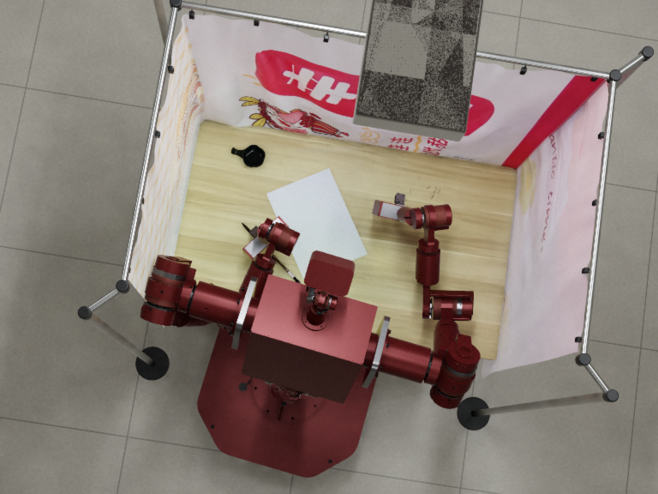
Give an estimate of the distance between point column 128, row 197 and the black ink pot at column 253, row 159.
Answer:
0.88 m.
i need the depth for point column 466, row 437
Answer:
3.99 m.
Compute the depth of the black ink pot at column 253, row 159 in camera coordinates.
Answer:
3.35 m.
Guess how far point column 525, row 160 is from the lens.
Answer:
3.29 m.
